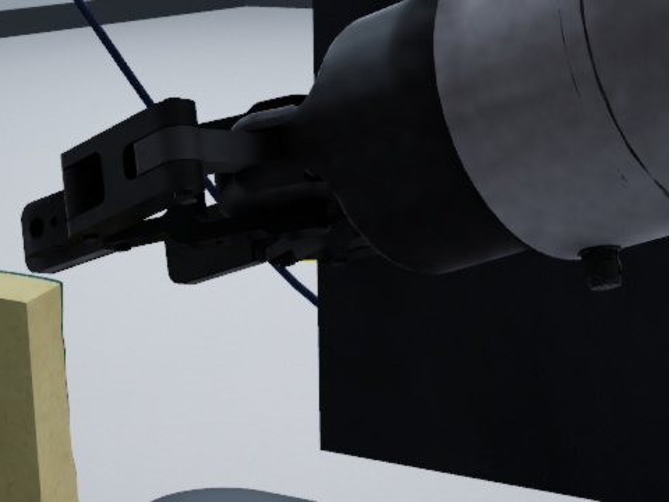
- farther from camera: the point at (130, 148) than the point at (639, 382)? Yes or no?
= no
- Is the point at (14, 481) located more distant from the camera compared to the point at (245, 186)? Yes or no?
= yes
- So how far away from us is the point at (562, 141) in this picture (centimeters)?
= 50.9
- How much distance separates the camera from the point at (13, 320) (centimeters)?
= 65.5
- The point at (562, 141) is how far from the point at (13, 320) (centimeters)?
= 21.9
